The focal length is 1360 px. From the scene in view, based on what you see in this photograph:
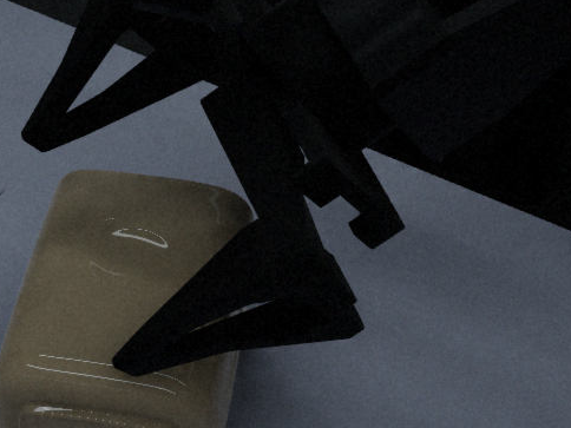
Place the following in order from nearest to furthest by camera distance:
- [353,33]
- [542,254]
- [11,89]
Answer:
[353,33], [542,254], [11,89]

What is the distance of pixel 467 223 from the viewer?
650mm

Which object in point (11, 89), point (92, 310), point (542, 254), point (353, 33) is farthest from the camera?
point (11, 89)

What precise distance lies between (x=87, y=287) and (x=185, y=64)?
0.298ft

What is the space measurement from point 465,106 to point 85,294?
15.6 cm

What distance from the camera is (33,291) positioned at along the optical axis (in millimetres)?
500

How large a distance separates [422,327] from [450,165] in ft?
2.07

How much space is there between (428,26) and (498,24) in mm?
21

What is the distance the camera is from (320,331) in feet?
1.47

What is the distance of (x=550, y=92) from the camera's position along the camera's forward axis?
43.90 inches

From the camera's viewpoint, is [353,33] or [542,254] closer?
[353,33]

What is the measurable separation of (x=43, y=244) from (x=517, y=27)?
0.20m

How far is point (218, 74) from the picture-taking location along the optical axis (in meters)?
1.28

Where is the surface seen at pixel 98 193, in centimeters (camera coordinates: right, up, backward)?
(-7.3, 0.8, -53.2)

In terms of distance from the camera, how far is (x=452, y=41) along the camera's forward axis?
0.41 metres

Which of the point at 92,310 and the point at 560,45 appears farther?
the point at 92,310

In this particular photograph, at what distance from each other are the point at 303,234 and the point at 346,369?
0.641 ft

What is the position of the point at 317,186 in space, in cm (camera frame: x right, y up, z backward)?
(1.0, 0.8, -41.5)

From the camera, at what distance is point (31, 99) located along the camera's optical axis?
0.69 metres

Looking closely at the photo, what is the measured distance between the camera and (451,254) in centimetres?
63.7

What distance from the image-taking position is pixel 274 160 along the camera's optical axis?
16.51 inches

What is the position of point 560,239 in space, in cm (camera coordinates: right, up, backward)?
(13.0, -1.2, -64.7)

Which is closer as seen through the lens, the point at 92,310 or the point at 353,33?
the point at 353,33
